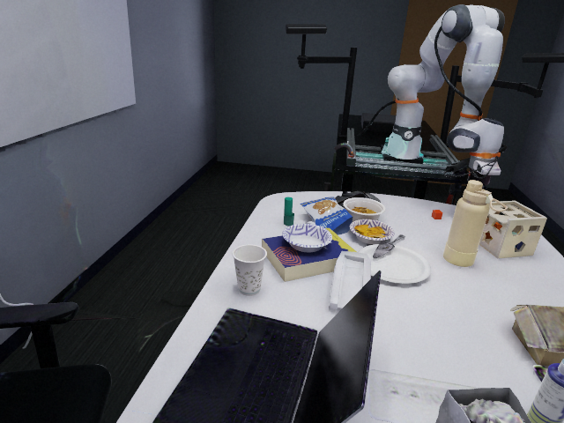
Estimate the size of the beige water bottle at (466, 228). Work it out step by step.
Actual span ≈ 20.7 cm
Edges: (456, 265), (474, 202)
Apparent span = sqrt((474 - 456)^2 + (265 - 202)^2) = 66 px
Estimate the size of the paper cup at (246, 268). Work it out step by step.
Actual span ≈ 13.3 cm
Edges: (242, 294), (251, 244)
Apparent span = sqrt((251 - 242)^2 + (294 - 244)^2) = 51 px
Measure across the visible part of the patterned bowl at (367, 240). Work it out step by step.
Actual span ≈ 14.6 cm
Edges: (352, 232), (394, 232)
Apparent span = 394 - 352 = 42 px
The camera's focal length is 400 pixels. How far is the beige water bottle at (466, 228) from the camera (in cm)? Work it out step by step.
Depth = focal length * actual span / apparent span = 400 * 20.7 / 66 = 125.5 cm
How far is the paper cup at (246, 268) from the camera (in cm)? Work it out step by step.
Depth = focal length * actual span / apparent span = 400 * 13.3 / 51 = 104.3 cm
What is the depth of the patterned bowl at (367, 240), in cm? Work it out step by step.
Depth = focal length * actual span / apparent span = 400 * 14.6 / 42 = 139.0 cm
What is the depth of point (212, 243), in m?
2.779
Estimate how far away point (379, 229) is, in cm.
138.4
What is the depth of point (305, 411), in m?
0.686
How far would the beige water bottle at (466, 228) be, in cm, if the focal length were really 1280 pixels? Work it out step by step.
Depth = focal length * actual span / apparent span = 1280 * 20.7 / 66 = 401.5 cm
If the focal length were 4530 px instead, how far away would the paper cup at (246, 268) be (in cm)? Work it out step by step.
Depth = focal length * actual span / apparent span = 4530 * 13.3 / 51 = 1181.4 cm
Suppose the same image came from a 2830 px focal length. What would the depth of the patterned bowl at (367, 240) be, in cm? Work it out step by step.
Depth = focal length * actual span / apparent span = 2830 * 14.6 / 42 = 983.8 cm
